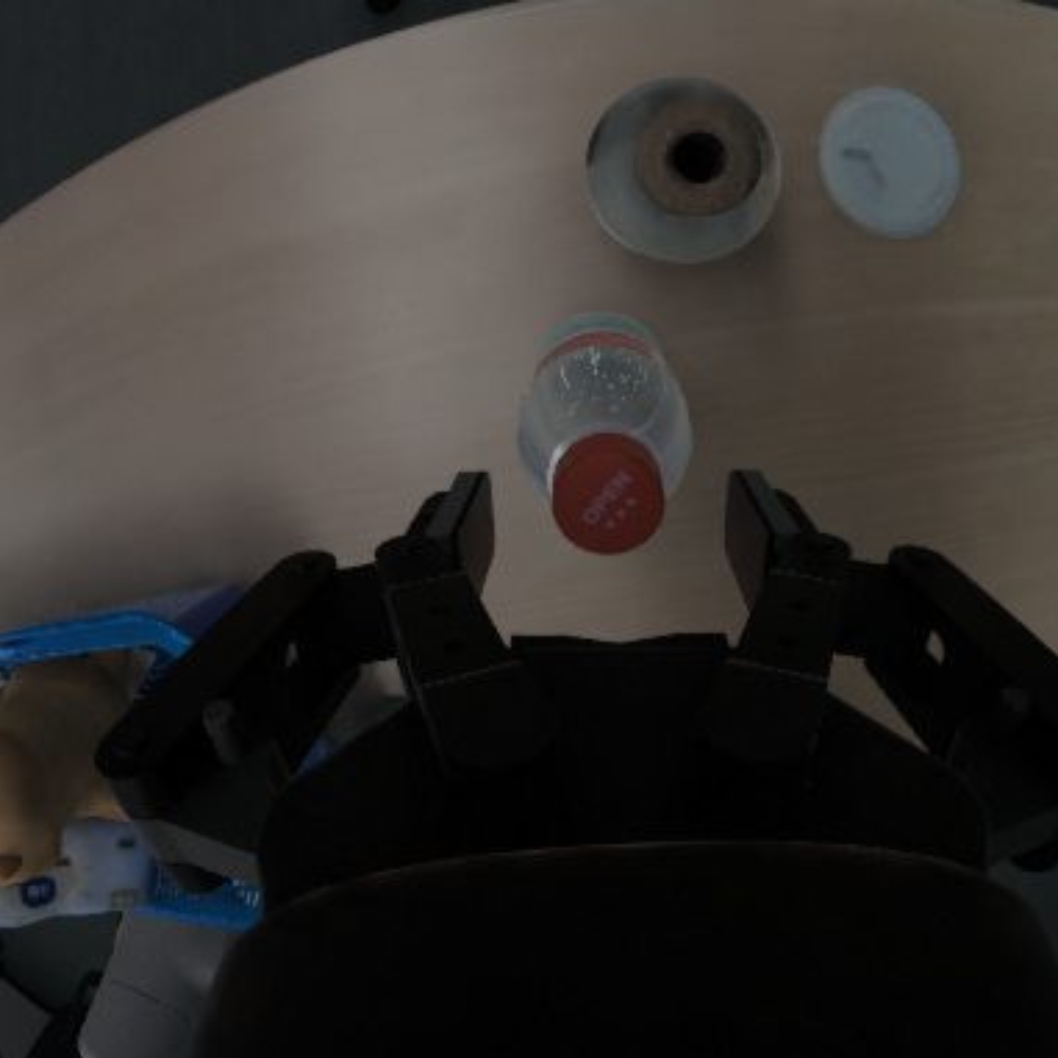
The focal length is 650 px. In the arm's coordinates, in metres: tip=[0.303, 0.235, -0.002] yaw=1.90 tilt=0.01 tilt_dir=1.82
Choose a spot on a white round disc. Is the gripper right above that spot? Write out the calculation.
White round disc: at (884, 192)
Where the gripper would land: (609, 505)
Gap right in the picture ~ 0.137 m
Gap up in the picture ~ 0.096 m
Picture right, in the arm's axes = (cos(yaw), sin(yaw)) = (cos(1.90), sin(1.90)) = (-0.323, 0.946)
Picture up, in the arm's axes = (-sin(yaw), cos(yaw)) = (-0.946, -0.323)
Move = gap right * picture right + gap up * picture up = 0.137 * (-0.323, 0.946) + 0.096 * (-0.946, -0.323) = (-0.135, 0.099) m
Target = tip + move = (0.303, 0.235) + (-0.135, 0.099) = (0.168, 0.334) m
Distance to move = sqrt((-0.135)**2 + 0.099**2) = 0.167 m
Lined up (within 0.02 m)? 0.167 >= 0.02, so no
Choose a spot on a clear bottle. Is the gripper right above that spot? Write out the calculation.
Clear bottle: at (576, 373)
Where the gripper would land: (609, 505)
Gap right in the picture ~ -0.009 m
Gap up in the picture ~ 0.024 m
Picture right, in the arm's axes = (cos(yaw), sin(yaw)) = (cos(1.90), sin(1.90)) = (-0.323, 0.946)
Picture up, in the arm's axes = (-sin(yaw), cos(yaw)) = (-0.946, -0.323)
Move = gap right * picture right + gap up * picture up = -0.009 * (-0.323, 0.946) + 0.024 * (-0.946, -0.323) = (-0.020, -0.016) m
Target = tip + move = (0.303, 0.235) + (-0.020, -0.016) = (0.283, 0.219) m
Distance to move = sqrt((-0.020)**2 + (-0.016)**2) = 0.026 m
Lined up (within 0.02 m)? 0.026 >= 0.02, so no
